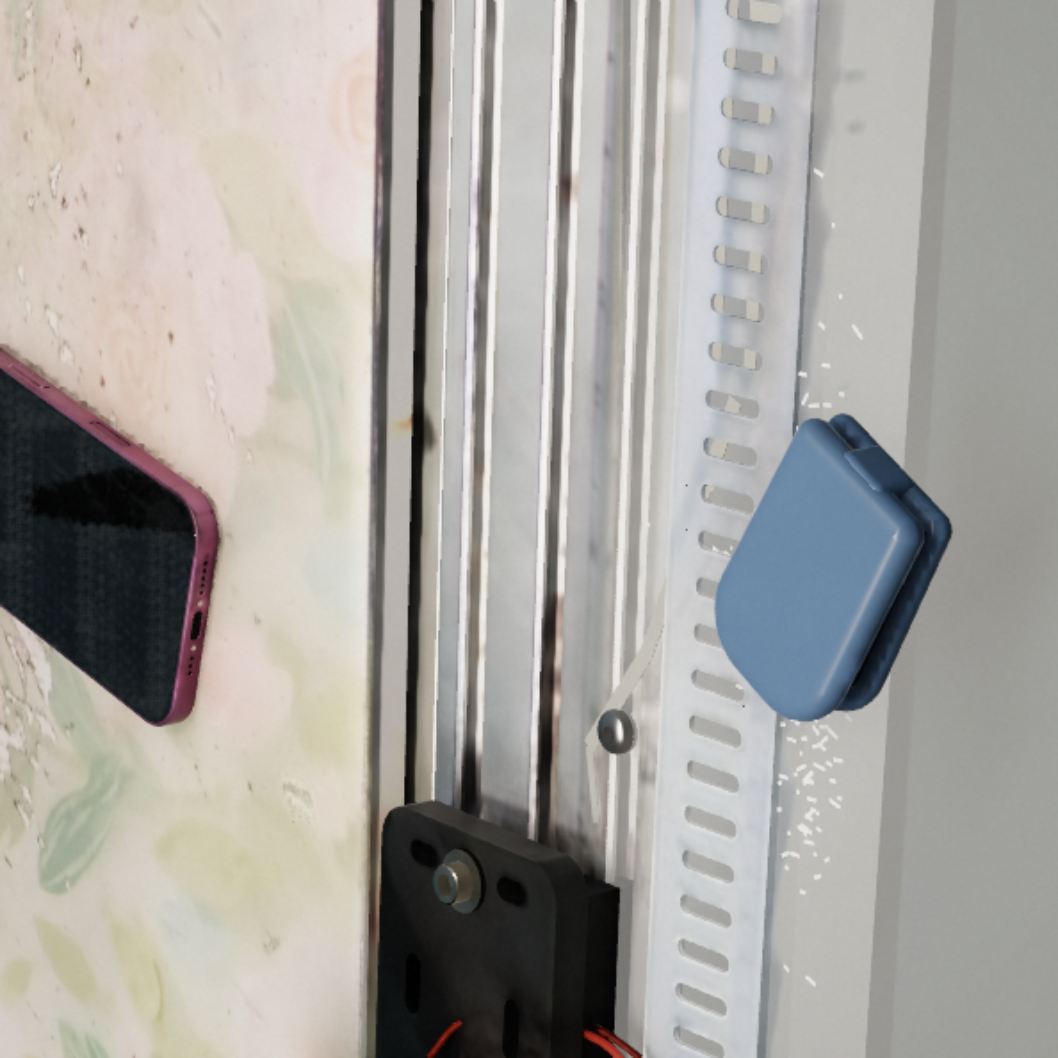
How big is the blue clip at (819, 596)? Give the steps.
Real span ~ 6.3 cm
Edge pixels: (766, 703), (889, 456)
Span in pixels = sqrt((889 - 766)**2 + (703 - 456)**2) = 276 px
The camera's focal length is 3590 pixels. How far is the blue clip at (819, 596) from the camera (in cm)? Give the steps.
Depth = focal length * real span / span in pixels = 3590 * 6.3 / 276 = 81.9 cm
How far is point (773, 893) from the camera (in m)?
0.841
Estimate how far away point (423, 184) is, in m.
0.926
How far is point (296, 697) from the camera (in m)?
0.969
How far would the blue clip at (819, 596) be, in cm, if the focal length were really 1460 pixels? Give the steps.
Depth = focal length * real span / span in pixels = 1460 * 6.3 / 276 = 33.3 cm
